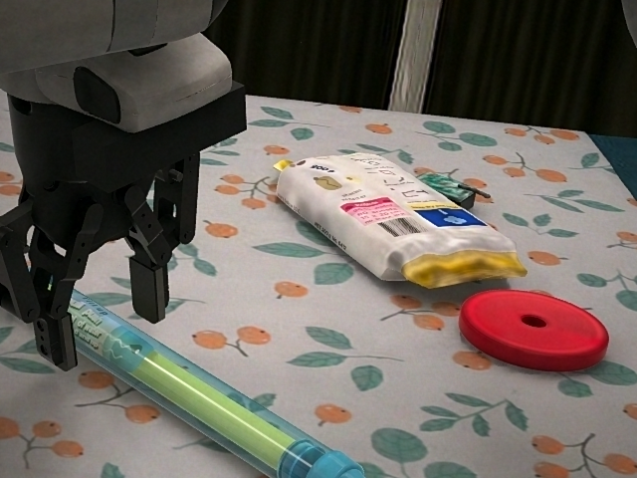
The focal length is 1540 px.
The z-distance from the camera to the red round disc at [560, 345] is 974 mm.
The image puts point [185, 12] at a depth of 655 mm.
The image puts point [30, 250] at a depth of 836 mm.
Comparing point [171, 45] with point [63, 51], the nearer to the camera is point [63, 51].
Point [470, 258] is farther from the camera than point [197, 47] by 302 mm.
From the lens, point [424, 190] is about 1145 mm away.
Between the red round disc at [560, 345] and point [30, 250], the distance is 344 mm.
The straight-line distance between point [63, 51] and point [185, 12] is 54 mm.
